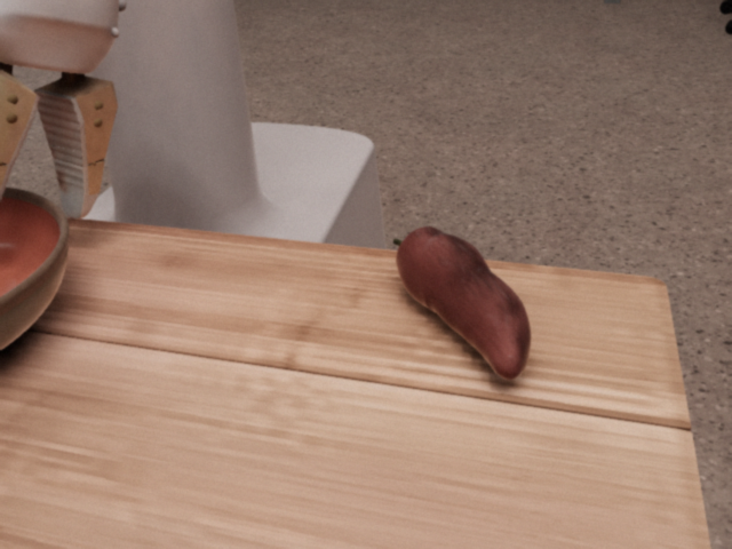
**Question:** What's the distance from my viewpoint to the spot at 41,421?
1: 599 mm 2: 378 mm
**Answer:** 2

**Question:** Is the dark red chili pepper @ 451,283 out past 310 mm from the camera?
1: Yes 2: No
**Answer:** 1

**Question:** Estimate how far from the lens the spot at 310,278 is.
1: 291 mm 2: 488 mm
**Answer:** 2

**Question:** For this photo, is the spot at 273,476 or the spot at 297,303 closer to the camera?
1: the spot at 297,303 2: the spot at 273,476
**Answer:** 2

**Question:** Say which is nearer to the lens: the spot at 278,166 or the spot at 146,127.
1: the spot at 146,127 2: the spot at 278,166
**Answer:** 1

